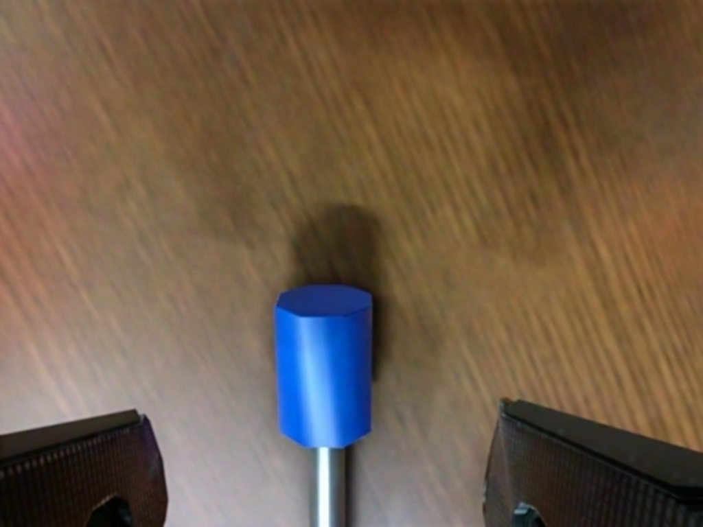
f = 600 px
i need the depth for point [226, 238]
10.9cm.
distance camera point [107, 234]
10.9cm.
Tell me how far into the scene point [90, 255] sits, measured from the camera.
11.0cm.
